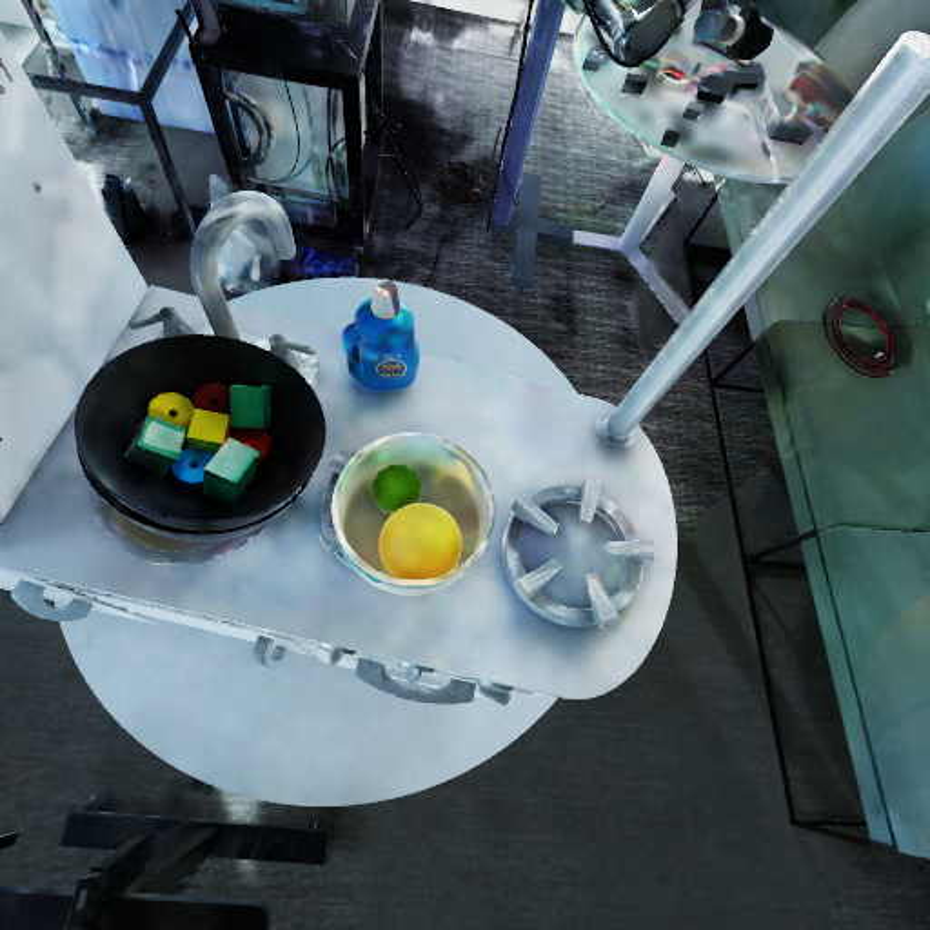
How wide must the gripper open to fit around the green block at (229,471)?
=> 37 mm.
